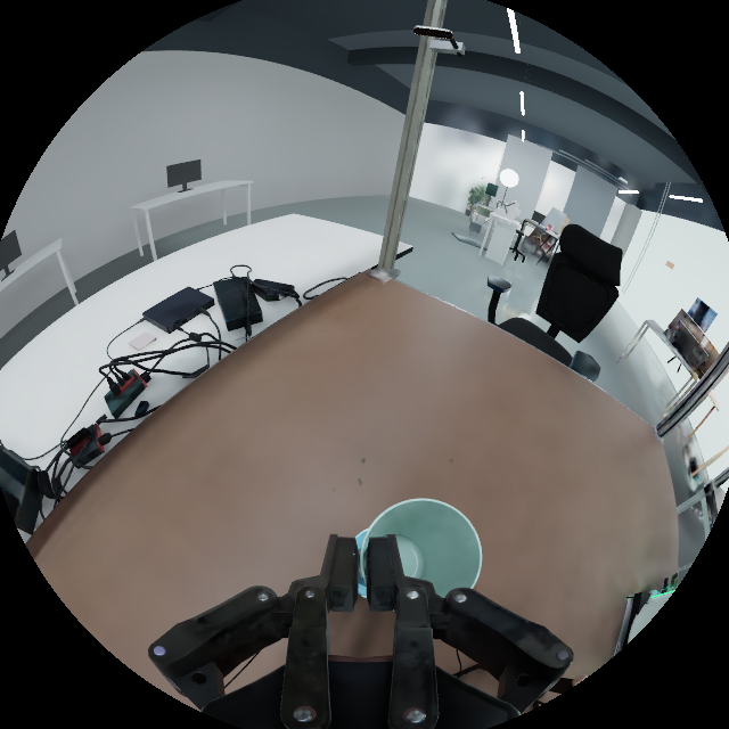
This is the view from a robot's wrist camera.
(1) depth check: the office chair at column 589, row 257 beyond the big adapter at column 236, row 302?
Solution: yes
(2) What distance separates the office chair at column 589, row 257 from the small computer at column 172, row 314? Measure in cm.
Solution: 177.3 cm
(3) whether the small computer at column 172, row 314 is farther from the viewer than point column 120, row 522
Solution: yes
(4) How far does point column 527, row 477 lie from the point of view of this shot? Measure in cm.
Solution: 36.3 cm
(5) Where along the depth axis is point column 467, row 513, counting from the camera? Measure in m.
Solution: 0.317 m
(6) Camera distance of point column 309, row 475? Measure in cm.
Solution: 33.6 cm
